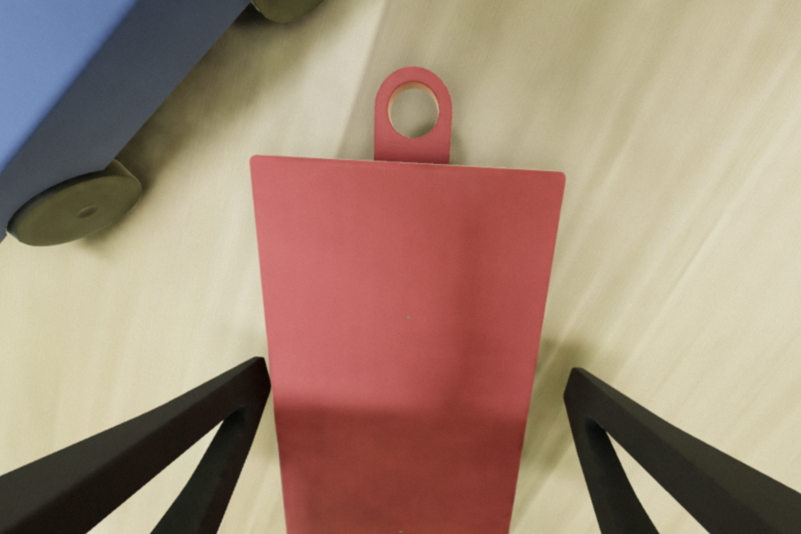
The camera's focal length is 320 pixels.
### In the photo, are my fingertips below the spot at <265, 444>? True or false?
false

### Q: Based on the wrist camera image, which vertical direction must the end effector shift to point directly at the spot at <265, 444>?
down

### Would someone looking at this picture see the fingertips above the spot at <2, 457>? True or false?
true

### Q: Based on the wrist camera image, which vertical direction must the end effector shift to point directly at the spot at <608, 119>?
up

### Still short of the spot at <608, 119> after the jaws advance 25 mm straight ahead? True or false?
true

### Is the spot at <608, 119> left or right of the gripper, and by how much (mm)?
right by 65

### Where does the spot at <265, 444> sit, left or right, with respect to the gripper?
left

